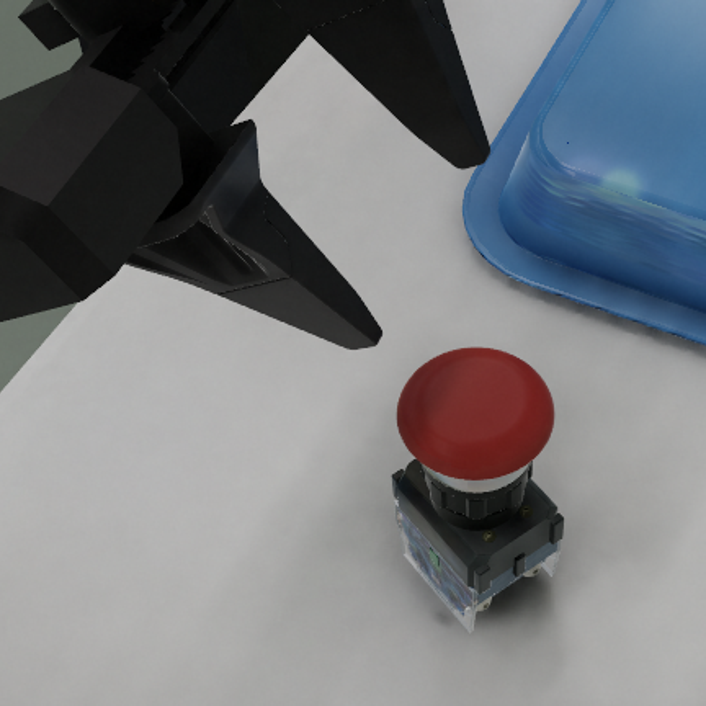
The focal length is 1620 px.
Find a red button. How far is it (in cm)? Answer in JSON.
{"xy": [469, 440], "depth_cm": 39.3}
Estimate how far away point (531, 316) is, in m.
0.520
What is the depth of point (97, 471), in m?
0.484
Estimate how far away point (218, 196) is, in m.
0.329
